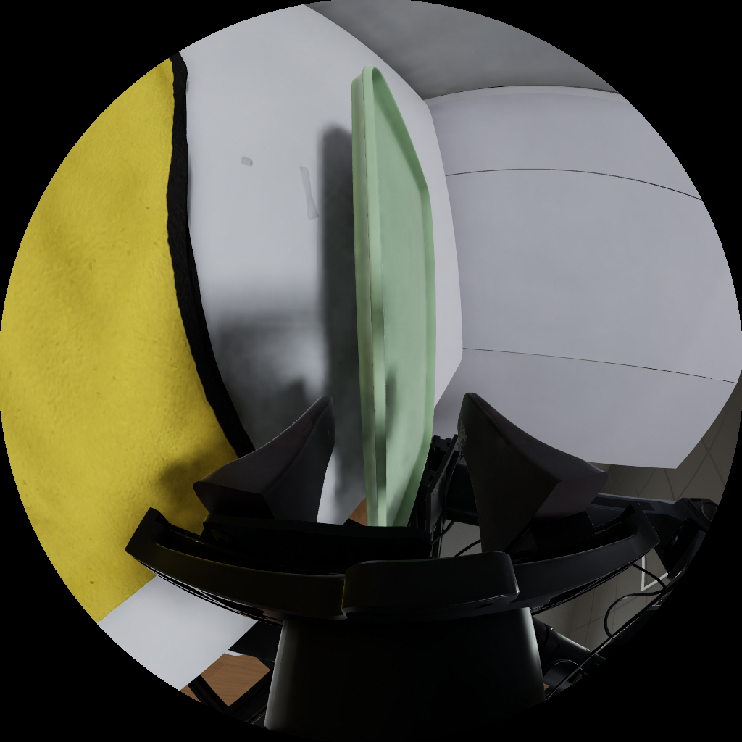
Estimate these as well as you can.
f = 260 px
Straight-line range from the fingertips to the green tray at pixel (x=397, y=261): 11.5 cm.
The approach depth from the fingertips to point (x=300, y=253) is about 6.9 cm.
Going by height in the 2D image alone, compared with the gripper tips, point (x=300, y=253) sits higher.
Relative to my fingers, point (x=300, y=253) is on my left.
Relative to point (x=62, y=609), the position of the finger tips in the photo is higher.
